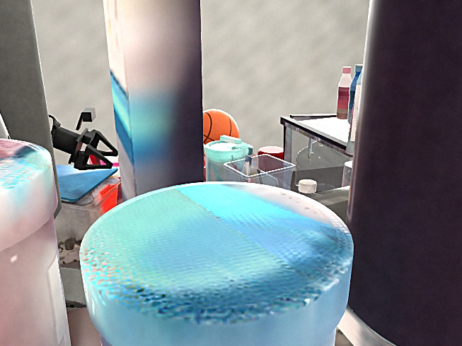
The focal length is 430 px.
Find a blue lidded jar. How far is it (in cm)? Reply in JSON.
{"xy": [250, 333], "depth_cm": 10.4}
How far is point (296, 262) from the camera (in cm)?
12.3
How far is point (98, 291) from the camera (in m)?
0.114
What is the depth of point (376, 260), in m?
0.173
